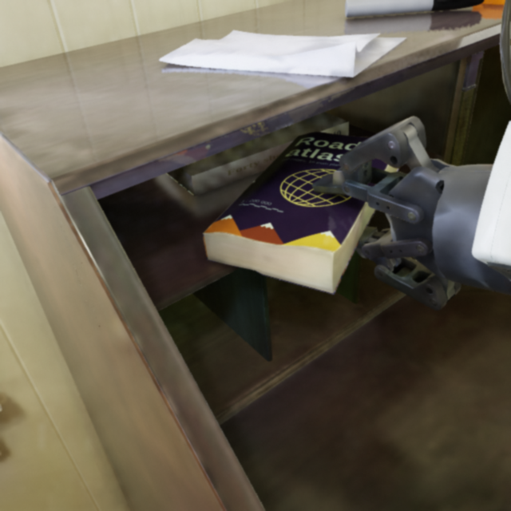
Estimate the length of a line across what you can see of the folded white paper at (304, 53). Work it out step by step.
Real span ≈ 17.8 cm
Edges: (172, 51), (383, 55)
Apparent span = √((383 − 172)² + (55 − 51)²) = 211 px
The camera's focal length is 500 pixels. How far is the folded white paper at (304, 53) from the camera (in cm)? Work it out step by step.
Depth = focal length × real span ÷ apparent span = 500 × 17.8 ÷ 211 = 42.2 cm
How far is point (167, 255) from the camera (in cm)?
39.9
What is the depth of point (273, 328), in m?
0.51
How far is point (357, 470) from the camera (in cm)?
38.4
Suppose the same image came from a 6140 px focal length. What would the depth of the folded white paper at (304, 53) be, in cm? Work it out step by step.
Depth = focal length × real span ÷ apparent span = 6140 × 17.8 ÷ 211 = 518.0 cm
